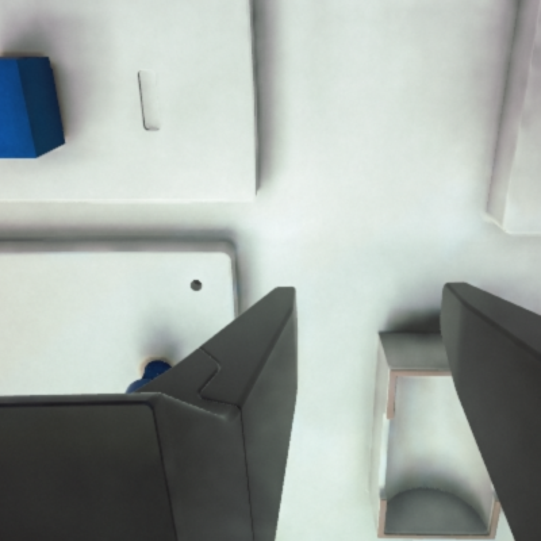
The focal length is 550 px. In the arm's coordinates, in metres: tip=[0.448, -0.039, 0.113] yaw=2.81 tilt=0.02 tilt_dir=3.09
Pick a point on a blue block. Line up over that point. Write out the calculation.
Blue block: pixel (8, 127)
Where the gripper would land: (348, 229)
Offset right in the image ≈ -0.077 m
Offset up in the image ≈ 0.035 m
Image right, in the arm's axes = (cos(yaw), sin(yaw)) = (cos(2.81), sin(2.81)) = (-0.946, 0.326)
Image up, in the arm's axes = (-sin(yaw), cos(yaw)) = (-0.326, -0.946)
Move = offset right × image right + offset up × image up = -0.077 × (-0.946, 0.326) + 0.035 × (-0.326, -0.946) = (0.061, -0.058) m
Goal = tip + move = (0.448, -0.039) + (0.061, -0.058) = (0.509, -0.097) m
Length of the move = √(0.061² + (-0.058)²) = 0.084 m
Lined up already (within 0.02 m)? 0.084 ≥ 0.02, so no
